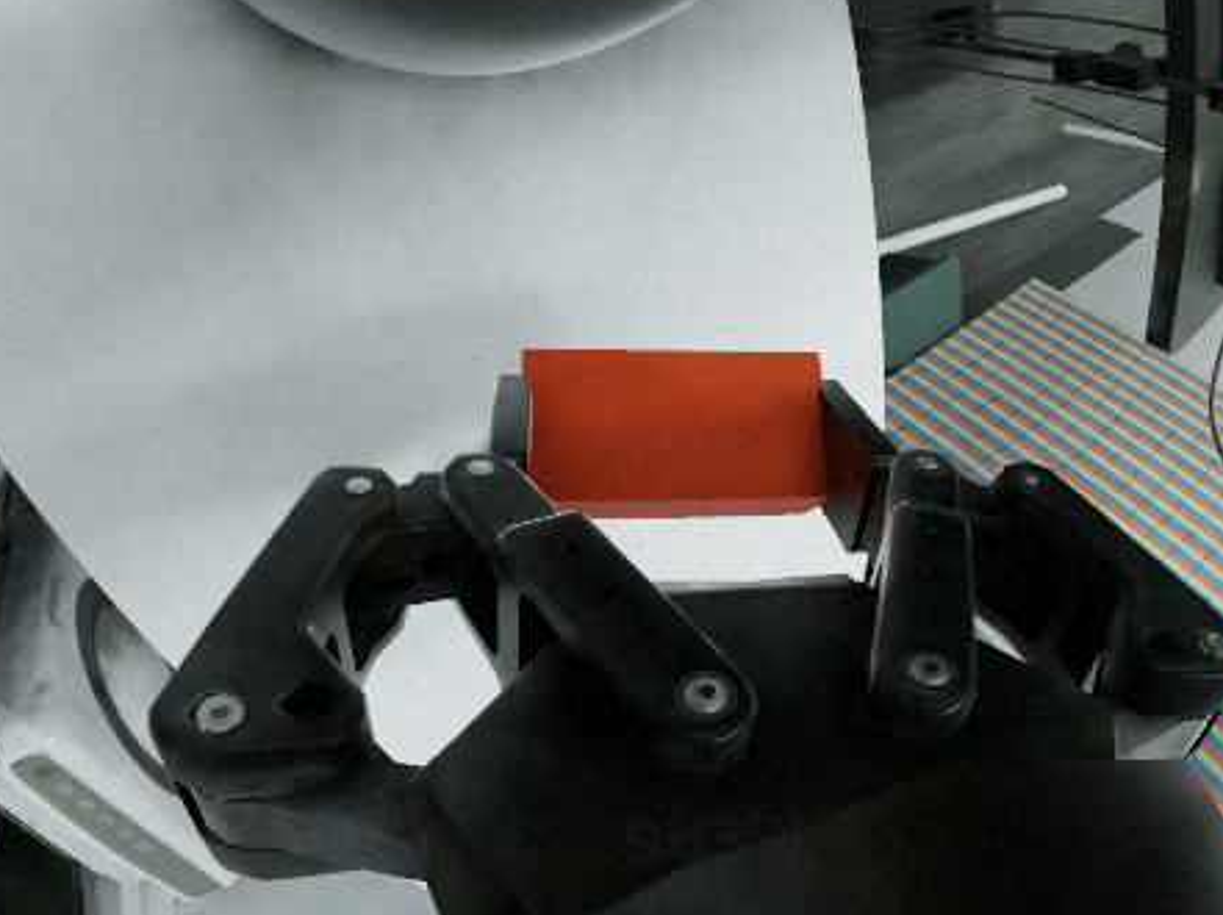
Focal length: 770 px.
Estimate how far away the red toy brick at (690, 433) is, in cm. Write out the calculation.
Real size ≈ 6.0 cm
Edges: (532, 433), (820, 433)
Size in the image = 820 - 532 = 288 px
Depth = focal length × real size / size in the image = 770 × 6.0 / 288 = 16.0 cm
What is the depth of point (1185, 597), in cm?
7.9
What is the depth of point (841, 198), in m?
0.254
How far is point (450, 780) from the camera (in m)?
0.066
